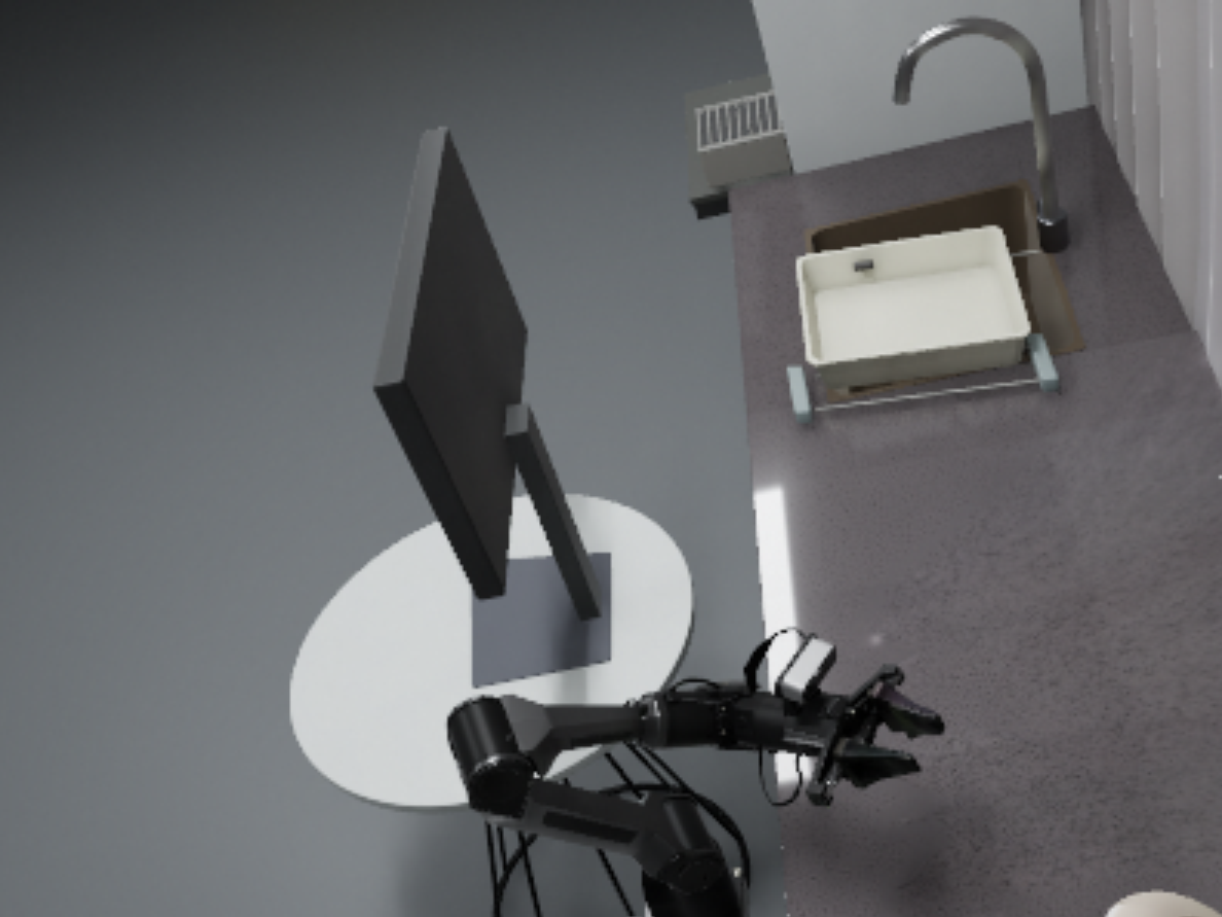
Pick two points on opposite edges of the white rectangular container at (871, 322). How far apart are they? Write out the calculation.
Actual size ~ 30.9 cm
Edges: (805, 334), (1024, 308)
Apparent size = sqrt((1024 - 805)**2 + (334 - 308)**2) = 221 px
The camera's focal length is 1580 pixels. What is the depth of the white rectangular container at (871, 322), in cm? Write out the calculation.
Depth = focal length * actual size / apparent size = 1580 * 30.9 / 221 = 220.9 cm
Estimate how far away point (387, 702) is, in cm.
218.9
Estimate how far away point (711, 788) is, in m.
2.816
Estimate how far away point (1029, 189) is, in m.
2.458
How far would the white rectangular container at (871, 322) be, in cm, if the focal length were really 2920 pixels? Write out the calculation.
Depth = focal length * actual size / apparent size = 2920 * 30.9 / 221 = 408.3 cm
